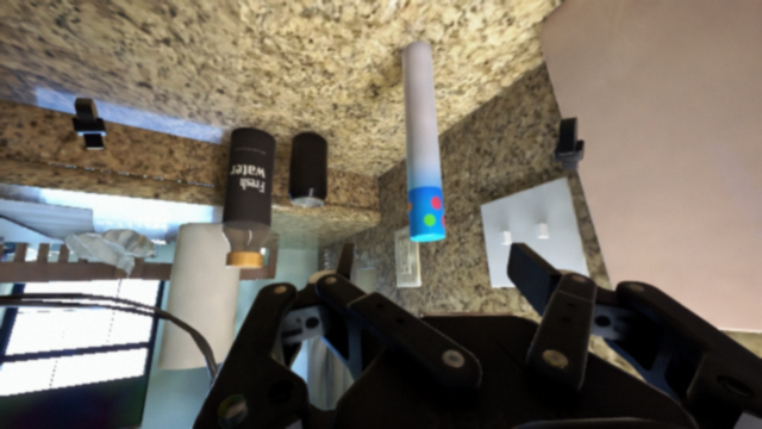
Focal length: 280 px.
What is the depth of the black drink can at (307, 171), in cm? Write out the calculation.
Physical span: about 13.0 cm
Edge pixels: (307, 208), (309, 132)
Span in pixels = sqrt((309 - 307)^2 + (208 - 132)^2) = 76 px
Depth = focal length * physical span / span in pixels = 280 * 13.0 / 76 = 47.9 cm
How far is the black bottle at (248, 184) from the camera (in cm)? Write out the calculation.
Physical span: about 20.0 cm
Edge pixels: (244, 251), (252, 127)
Span in pixels = sqrt((252 - 244)^2 + (251 - 127)^2) = 124 px
Depth = focal length * physical span / span in pixels = 280 * 20.0 / 124 = 45.2 cm
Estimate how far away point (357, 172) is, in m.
0.65
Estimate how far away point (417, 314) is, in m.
0.50
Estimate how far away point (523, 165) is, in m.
0.35
